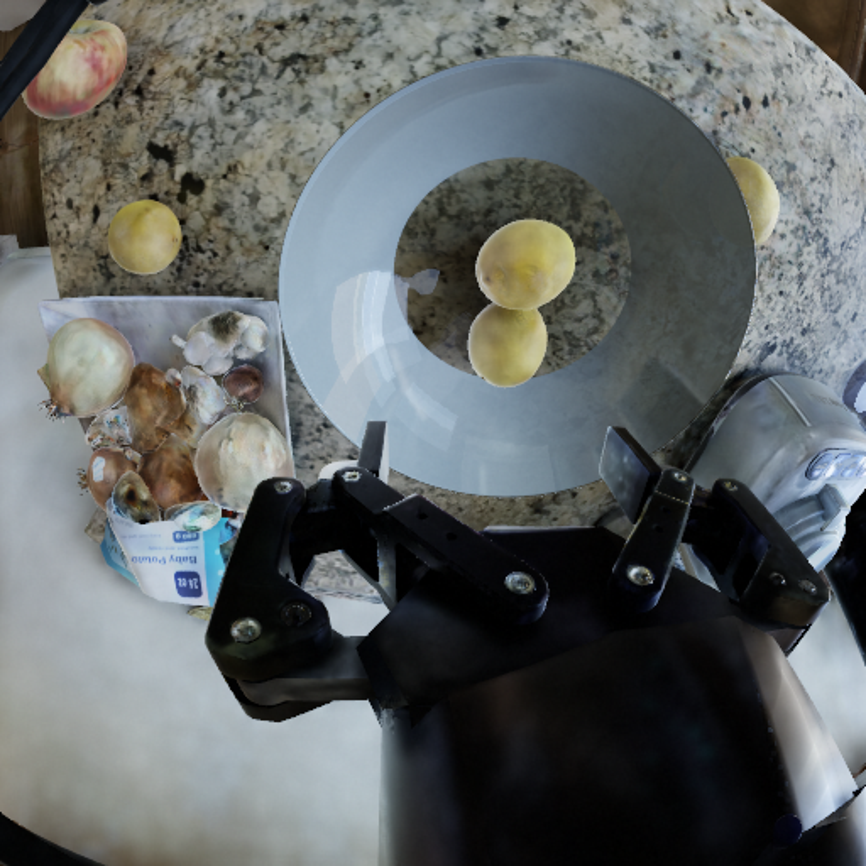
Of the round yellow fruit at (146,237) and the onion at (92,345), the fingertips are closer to the round yellow fruit.
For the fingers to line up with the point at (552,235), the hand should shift 5.0 centimetres to the right.
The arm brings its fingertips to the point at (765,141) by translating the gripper 24.3 centimetres to the right, 19.5 centimetres up and 12.5 centimetres forward.
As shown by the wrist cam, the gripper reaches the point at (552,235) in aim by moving up.
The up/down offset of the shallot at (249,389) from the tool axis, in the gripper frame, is 3.5 centimetres down.
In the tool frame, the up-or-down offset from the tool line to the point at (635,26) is 25.1 centimetres up.
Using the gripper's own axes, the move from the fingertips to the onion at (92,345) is 30.0 centimetres to the left, 2.5 centimetres up and 11.8 centimetres forward.
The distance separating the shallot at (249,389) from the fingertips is 23.8 centimetres.
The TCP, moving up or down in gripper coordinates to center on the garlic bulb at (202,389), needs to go 3.3 centimetres down.
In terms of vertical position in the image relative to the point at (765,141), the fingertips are further down.
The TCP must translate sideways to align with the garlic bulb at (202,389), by 21.9 centimetres to the left.
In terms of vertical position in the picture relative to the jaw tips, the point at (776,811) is further down.
